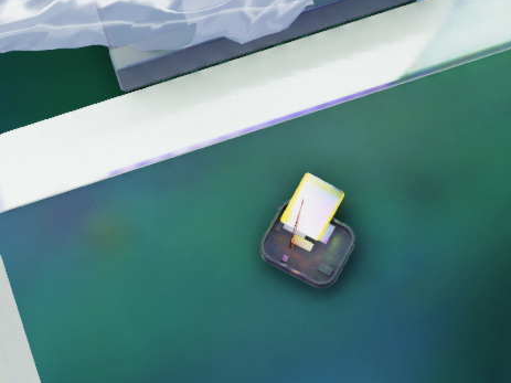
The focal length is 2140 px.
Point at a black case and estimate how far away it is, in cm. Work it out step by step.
Pixel: (299, 221)
Endpoints: (290, 274), (337, 188)
Apparent size = √((337 - 290)² + (274 - 188)²) = 98 px
Physical size ≈ 5.9 cm
Depth = focal length × physical size / apparent size = 2140 × 5.9 / 98 = 128.8 cm
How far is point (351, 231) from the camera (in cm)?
128.7
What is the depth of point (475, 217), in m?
1.30
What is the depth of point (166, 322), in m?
1.29
